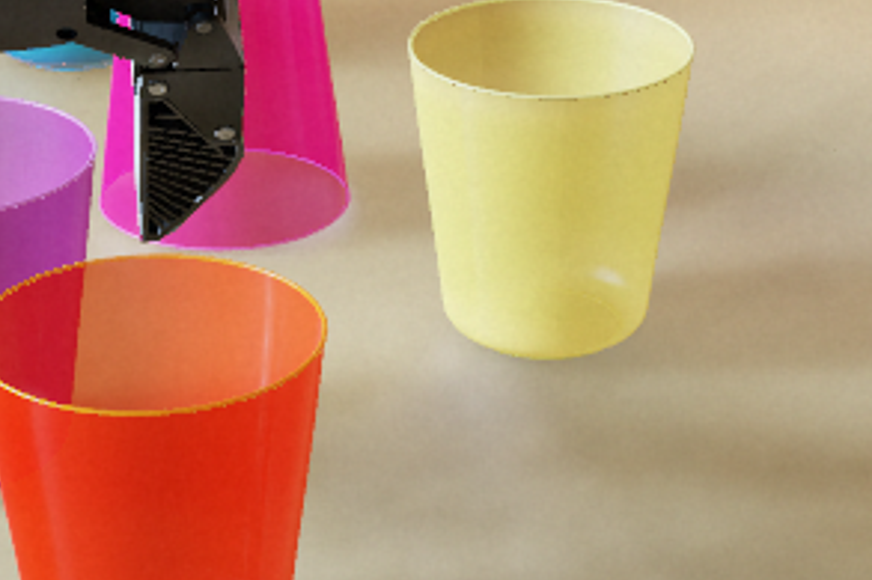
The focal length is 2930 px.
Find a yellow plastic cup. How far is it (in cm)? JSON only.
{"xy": [525, 236], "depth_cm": 78.2}
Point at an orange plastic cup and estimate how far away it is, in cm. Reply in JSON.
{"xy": [183, 471], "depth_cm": 61.0}
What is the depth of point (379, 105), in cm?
98.1
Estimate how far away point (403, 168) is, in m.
0.932
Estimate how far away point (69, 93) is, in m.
0.992
